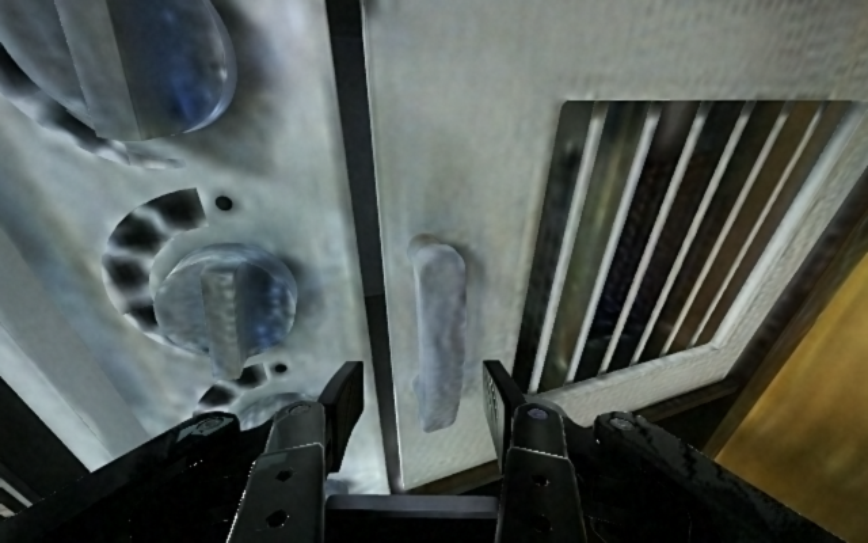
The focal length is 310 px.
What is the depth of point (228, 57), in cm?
7.5
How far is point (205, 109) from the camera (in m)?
0.075
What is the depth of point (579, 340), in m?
0.210
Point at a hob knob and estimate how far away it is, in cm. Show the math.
Position in the image: (244, 295)
Opposite edges: (183, 348), (275, 256)
Span in the image = √((275 - 183)² + (348 - 256)²) = 130 px
Real span ≈ 4.1 cm
Distance from the camera = focal length · real span / span in the image = 310 · 4.1 / 130 = 9.8 cm
